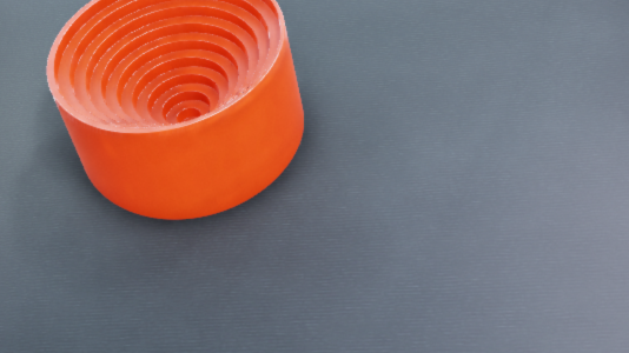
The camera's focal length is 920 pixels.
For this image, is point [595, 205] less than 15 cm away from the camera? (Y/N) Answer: N
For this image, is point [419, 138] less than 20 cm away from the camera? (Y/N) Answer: N
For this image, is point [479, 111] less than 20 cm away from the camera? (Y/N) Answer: N
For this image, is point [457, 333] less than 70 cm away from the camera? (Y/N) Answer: Y
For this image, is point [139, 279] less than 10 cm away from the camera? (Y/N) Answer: N
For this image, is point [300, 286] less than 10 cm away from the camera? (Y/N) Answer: N
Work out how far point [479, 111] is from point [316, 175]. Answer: Approximately 7.5 cm.
